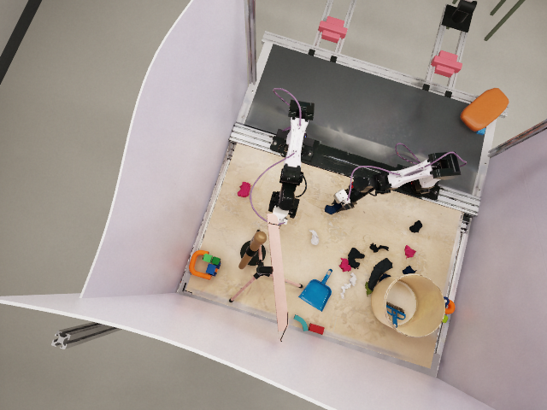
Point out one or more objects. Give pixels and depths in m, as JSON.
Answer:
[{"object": "long black scrap", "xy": [382, 269], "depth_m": 1.766}, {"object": "pink tripod stand", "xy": [276, 250], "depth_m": 1.352}, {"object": "blue dustpan", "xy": [316, 296], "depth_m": 1.741}, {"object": "orange rounded block", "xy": [491, 111], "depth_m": 1.875}, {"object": "large cream bucket", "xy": [414, 292], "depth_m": 1.751}, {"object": "black stand", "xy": [249, 256], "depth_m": 1.561}]

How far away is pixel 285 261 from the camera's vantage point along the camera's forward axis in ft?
5.798

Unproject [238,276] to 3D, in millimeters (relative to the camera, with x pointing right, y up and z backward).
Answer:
(-153, -314, -1749)

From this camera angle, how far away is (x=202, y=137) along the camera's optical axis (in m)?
1.442

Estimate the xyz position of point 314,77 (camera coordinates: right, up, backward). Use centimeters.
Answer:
(19.8, 62.3, -193.5)

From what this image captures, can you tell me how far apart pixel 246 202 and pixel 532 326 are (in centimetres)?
116.6

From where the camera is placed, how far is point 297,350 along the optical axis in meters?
1.125

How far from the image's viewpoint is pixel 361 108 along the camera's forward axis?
6.271 ft

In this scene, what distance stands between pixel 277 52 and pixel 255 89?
0.225m

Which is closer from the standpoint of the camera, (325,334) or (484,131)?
(325,334)

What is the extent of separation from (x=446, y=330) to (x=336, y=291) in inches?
20.85

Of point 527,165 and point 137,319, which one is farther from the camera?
point 527,165

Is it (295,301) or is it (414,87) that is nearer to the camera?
(295,301)

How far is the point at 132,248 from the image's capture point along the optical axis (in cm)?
104.9

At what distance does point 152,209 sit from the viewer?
44.47 inches

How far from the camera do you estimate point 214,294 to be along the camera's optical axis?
1731 millimetres

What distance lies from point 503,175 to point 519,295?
57.6 cm

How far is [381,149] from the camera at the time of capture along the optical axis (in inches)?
73.84
